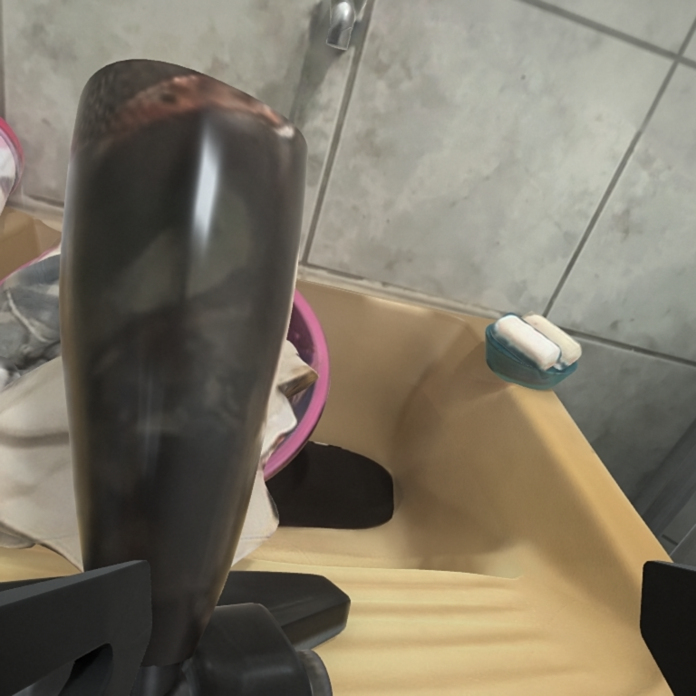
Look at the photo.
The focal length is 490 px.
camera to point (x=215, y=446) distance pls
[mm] Approx. 162 mm.
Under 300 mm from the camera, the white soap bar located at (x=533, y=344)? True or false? False.
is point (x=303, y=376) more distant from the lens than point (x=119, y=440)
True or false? True.
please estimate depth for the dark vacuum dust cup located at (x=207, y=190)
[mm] Approx. 174 mm.
